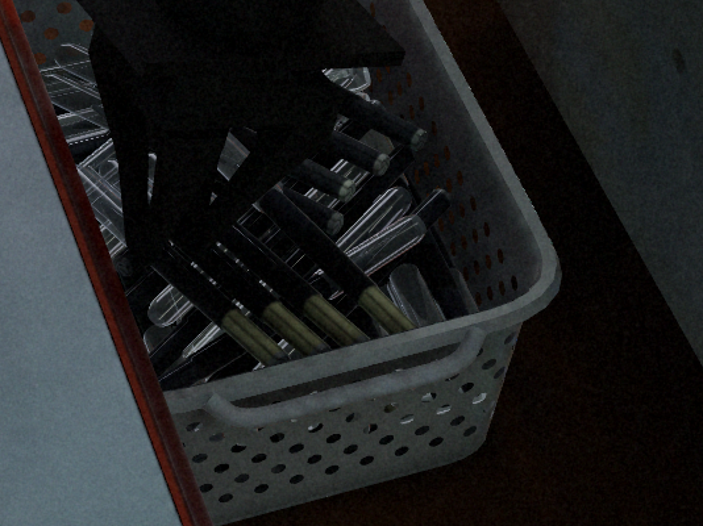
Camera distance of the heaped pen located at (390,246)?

1148 mm.

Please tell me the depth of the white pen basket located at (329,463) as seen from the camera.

1145 mm.

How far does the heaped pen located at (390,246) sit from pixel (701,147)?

139 mm.

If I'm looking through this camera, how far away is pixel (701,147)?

1060 mm.

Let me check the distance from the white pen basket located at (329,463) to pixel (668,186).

160 mm.

